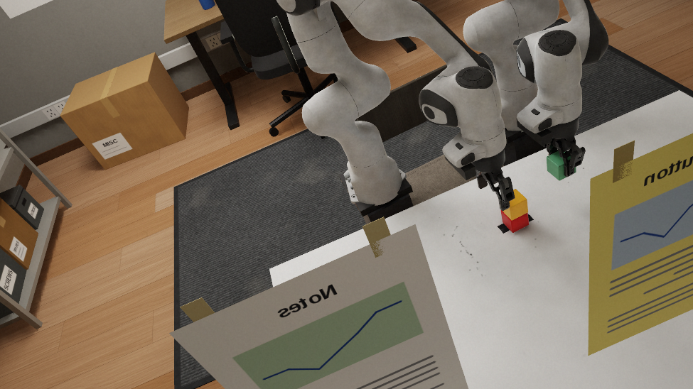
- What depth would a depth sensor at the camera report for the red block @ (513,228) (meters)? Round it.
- 1.3 m
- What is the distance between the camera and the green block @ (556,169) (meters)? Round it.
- 1.2 m
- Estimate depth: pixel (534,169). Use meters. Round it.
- 1.4 m
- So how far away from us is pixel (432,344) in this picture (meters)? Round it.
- 0.5 m
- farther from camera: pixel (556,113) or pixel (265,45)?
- pixel (265,45)
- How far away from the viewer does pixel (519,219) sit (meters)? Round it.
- 1.2 m
